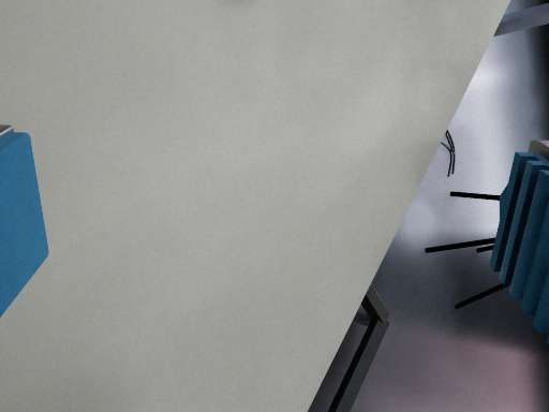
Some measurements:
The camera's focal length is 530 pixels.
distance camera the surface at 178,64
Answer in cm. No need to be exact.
It's roughly 22 cm from the lens.
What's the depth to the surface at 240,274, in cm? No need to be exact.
Somewhere near 25 cm.
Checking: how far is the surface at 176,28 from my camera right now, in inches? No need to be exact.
9 in or so.
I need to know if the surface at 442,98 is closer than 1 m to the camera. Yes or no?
yes
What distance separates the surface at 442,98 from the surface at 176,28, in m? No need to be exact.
Around 0.24 m, point to point.
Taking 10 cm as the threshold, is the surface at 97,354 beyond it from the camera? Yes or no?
yes
